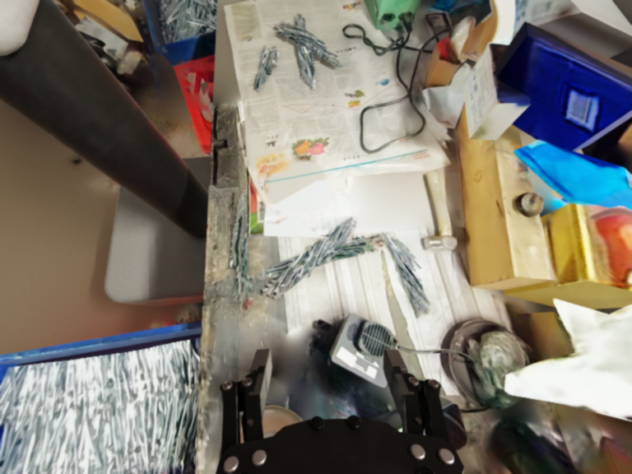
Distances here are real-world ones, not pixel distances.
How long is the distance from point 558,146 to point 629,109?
0.067 m

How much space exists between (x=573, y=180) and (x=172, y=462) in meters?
0.726

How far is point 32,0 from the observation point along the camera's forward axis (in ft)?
0.877

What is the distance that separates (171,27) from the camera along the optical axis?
2.624ft

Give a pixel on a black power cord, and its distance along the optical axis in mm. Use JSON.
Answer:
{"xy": [391, 48], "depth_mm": 558}

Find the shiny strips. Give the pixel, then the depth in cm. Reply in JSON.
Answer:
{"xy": [159, 439], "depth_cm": 46.9}

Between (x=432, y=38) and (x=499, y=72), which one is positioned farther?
(x=432, y=38)

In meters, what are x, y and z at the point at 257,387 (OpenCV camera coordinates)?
(-0.030, 0.076, 0.136)

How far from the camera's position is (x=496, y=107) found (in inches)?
13.33

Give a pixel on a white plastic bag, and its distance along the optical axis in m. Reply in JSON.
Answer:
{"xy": [592, 339], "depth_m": 0.314}

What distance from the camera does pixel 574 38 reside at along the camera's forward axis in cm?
37.3

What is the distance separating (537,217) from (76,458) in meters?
0.817

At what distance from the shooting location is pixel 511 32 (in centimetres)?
35.5

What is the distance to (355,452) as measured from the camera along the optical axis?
0.339ft

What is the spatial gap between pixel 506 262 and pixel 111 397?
2.240 ft

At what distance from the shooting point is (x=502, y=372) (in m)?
0.344

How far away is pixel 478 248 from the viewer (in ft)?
1.369

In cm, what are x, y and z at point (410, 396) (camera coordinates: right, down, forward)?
(4.7, 7.9, 13.3)

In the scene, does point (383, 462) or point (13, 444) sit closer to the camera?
point (383, 462)

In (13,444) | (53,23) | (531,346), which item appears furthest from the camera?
(13,444)
